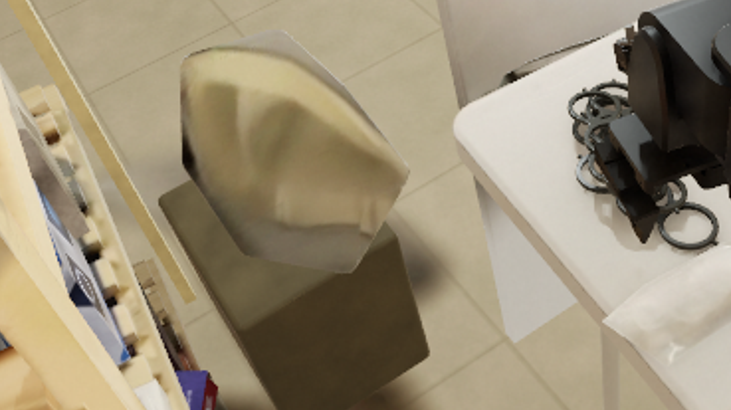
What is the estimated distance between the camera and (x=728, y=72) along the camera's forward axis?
50.9 centimetres

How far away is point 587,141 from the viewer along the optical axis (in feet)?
3.029

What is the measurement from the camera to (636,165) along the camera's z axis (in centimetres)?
63.4

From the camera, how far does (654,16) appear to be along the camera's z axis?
56.7cm

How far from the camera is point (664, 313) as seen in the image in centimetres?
80.2

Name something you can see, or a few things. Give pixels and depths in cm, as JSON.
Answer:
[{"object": "white translucent bag", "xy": [724, 282], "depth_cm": 81.0}]

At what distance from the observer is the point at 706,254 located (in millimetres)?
850

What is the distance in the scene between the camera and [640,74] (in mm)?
599
